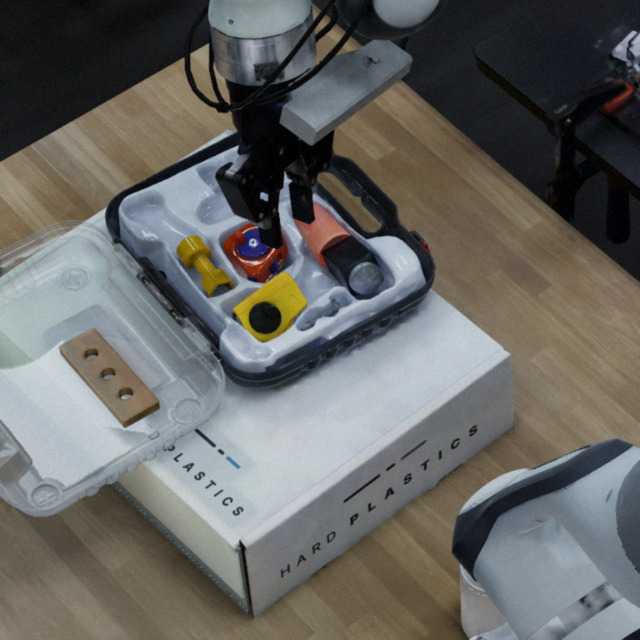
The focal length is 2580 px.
1. What depth would a depth sensor at the camera report for the brown wooden block at (123, 408)? Round it.
2.4 m
2. Pick the nearer of the silver-topped black container at (351, 269) and the spot at pixel (421, 6).
the spot at pixel (421, 6)
3. What's the camera's distance to the yellow cylindrical toy at (202, 256)? Round it.
2.5 m
4. Give me the range from the camera to the spot at pixel (502, 471). Round it.
2.5 m
5. Need depth of the spot at pixel (279, 314) from the camera. Round it.
2.4 m
6. Between the spot at pixel (422, 584) and the spot at pixel (626, 32), what's closest to the camera?
the spot at pixel (422, 584)
